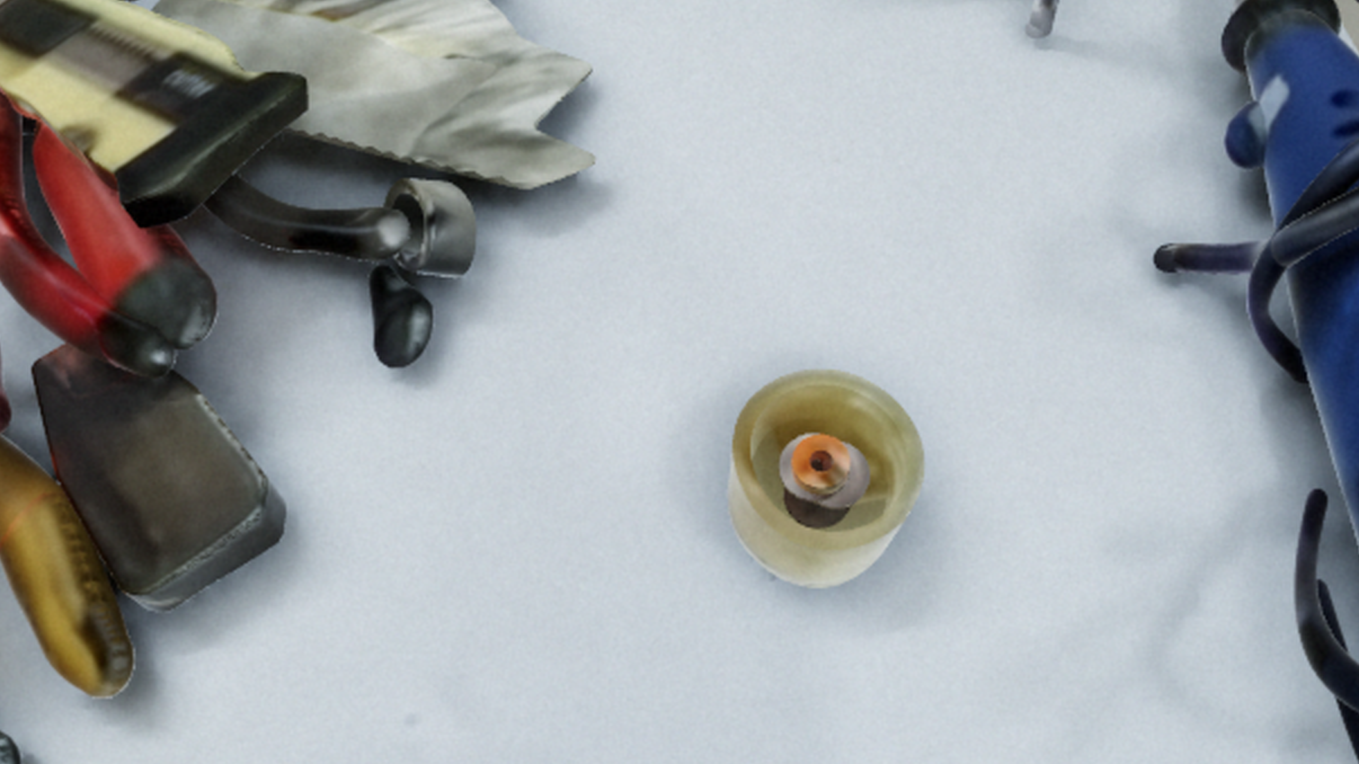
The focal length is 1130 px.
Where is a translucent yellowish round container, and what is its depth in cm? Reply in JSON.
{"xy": [830, 409], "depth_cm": 18.5}
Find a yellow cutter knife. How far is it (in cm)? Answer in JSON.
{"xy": [19, 32], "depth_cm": 19.6}
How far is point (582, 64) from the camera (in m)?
0.22
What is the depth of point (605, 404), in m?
0.20
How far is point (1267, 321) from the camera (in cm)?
18.2
